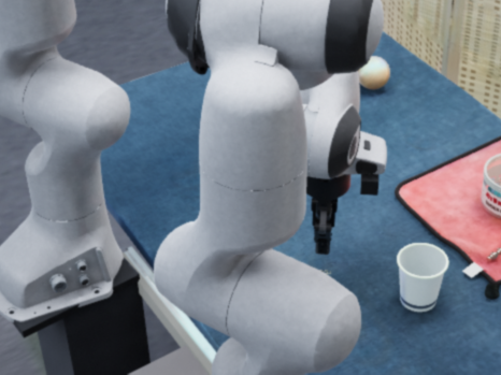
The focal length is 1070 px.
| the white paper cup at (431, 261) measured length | 0.3 ft |
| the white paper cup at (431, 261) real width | 0.2 ft |
